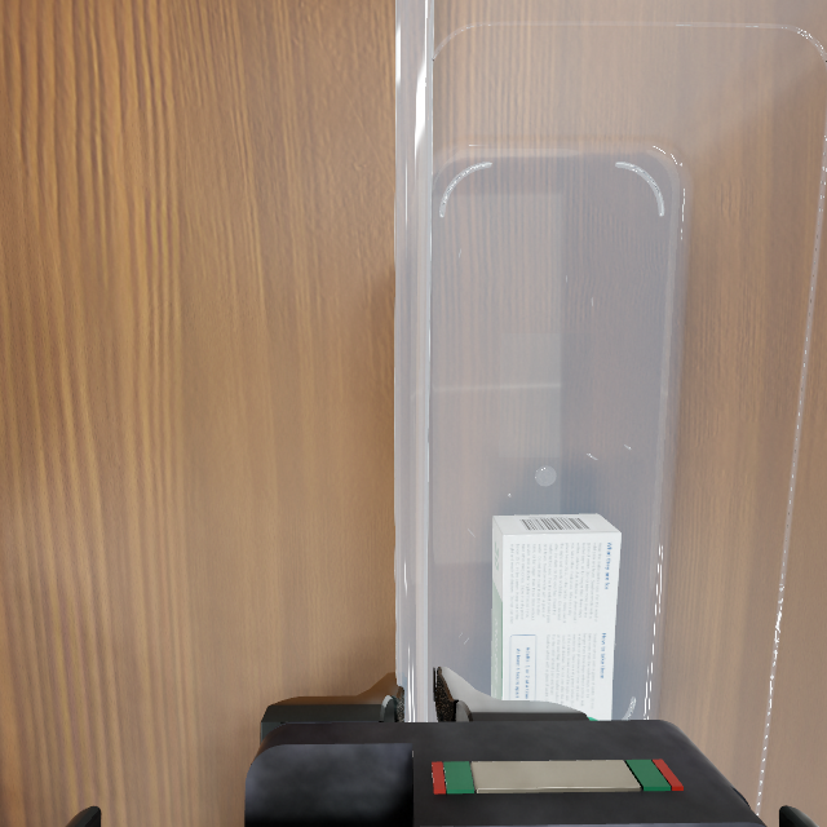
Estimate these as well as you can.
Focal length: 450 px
Could you work out how far sideways the hand needs to shift to line up with the white box at pixel (565, 654)? Answer: right: 64 mm
What is the projected distance from the fingertips to the white box at pixel (565, 654) along the approach direction? Answer: 51 mm
